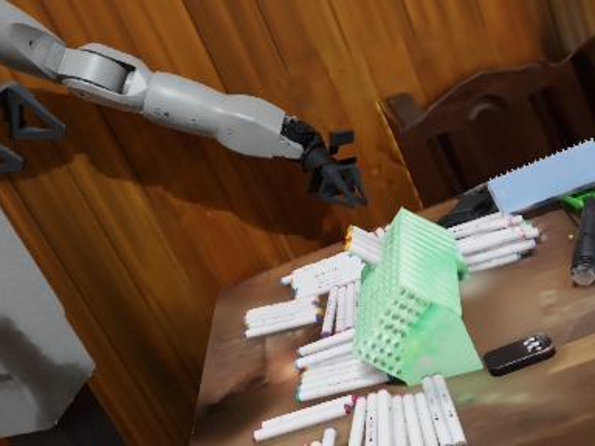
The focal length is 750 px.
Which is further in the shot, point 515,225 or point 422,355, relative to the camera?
point 515,225

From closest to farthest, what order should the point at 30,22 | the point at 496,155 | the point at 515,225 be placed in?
the point at 515,225
the point at 30,22
the point at 496,155

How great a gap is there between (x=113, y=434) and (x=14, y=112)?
734mm

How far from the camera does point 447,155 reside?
167.7 cm

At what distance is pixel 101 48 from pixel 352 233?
66.1 centimetres

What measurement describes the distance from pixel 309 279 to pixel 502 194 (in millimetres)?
395

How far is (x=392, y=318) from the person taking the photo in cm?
102.8

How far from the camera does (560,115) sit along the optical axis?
5.339 feet

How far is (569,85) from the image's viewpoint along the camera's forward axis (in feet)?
5.241

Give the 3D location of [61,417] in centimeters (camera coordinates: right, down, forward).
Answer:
(-40.4, 33.2, 127.8)

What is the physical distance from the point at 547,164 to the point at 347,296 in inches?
17.94

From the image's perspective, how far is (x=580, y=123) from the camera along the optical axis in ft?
5.355

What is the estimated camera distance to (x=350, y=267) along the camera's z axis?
1422 mm

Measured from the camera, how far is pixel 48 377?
4.110 feet

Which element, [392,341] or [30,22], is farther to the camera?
[30,22]

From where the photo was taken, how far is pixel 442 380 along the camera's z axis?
1021 mm

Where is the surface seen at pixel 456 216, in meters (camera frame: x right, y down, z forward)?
(0.296, -0.013, 1.404)
